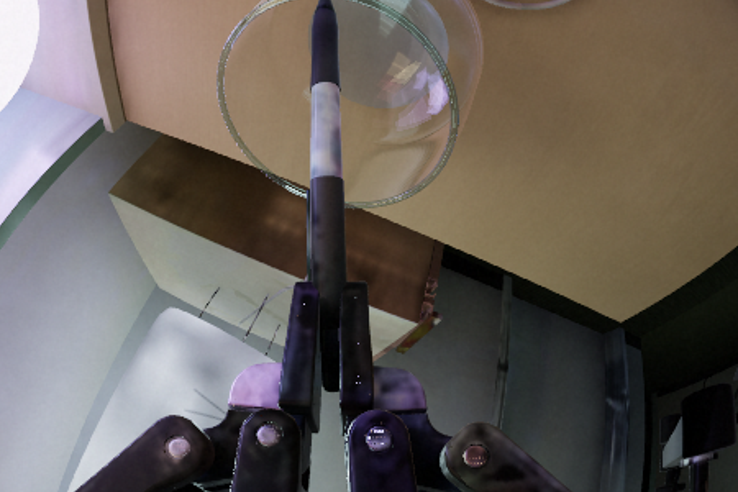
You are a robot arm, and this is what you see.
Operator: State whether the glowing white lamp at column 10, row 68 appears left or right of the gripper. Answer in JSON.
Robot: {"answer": "left"}
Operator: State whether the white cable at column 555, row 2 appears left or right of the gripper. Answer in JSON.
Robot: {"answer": "right"}
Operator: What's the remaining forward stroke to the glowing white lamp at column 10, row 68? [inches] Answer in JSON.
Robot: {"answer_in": 4}
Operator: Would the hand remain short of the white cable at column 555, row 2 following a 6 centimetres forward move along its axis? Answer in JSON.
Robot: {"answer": true}
